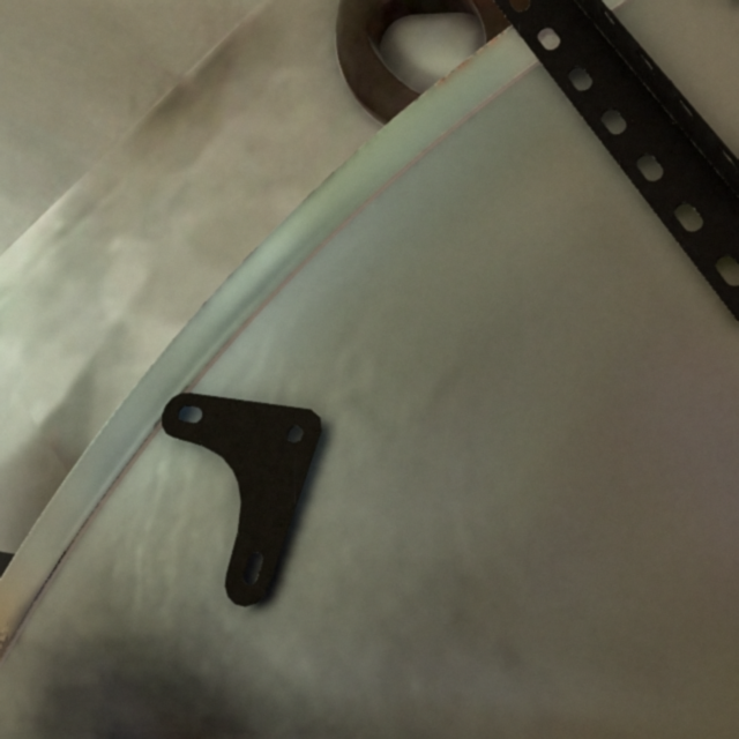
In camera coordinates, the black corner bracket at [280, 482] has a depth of 37 centimetres.
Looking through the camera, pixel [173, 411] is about 41 centimetres away.
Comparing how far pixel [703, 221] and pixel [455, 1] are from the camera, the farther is pixel [455, 1].
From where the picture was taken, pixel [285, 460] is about 38 centimetres away.
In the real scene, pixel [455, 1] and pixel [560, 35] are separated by 104 centimetres, point to point.
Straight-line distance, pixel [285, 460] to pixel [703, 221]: 17 centimetres.
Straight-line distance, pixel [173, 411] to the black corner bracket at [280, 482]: 6 centimetres.
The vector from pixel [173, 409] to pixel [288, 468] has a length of 6 centimetres.
